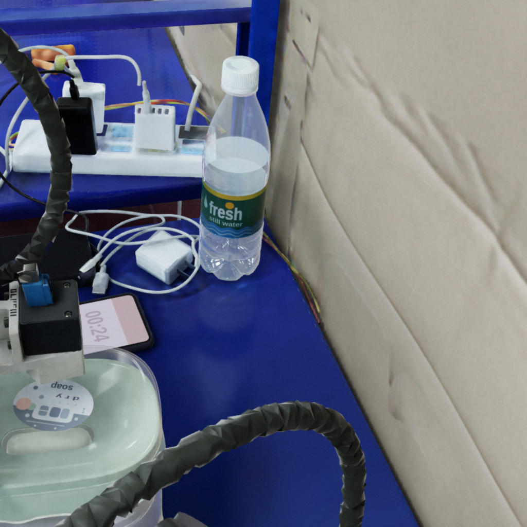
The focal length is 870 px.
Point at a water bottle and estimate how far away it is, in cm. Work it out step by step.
Pixel: (233, 257)
Edge pixels: (202, 180), (267, 185)
Apparent span = √((267 - 202)² + (185 - 180)²) = 65 px
True span ≈ 6.0 cm
Distance = focal length × true span / apparent span = 870 × 6.0 / 65 = 80.3 cm
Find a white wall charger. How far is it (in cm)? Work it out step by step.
Pixel: (179, 257)
Edge pixels: (139, 266), (192, 258)
Apparent span = √((192 - 139)² + (266 - 258)²) = 54 px
True span ≈ 5.4 cm
Distance = focal length × true span / apparent span = 870 × 5.4 / 54 = 87.0 cm
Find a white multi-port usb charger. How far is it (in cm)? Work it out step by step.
Pixel: (154, 129)
Edge pixels: (134, 115), (175, 115)
Apparent span = 175 - 134 = 41 px
True span ≈ 4.5 cm
Distance = focal length × true span / apparent span = 870 × 4.5 / 41 = 95.5 cm
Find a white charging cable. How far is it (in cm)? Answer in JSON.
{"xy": [98, 286], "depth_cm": 84.9}
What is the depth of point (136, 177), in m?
0.998
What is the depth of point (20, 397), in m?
0.492
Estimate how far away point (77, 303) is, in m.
0.444
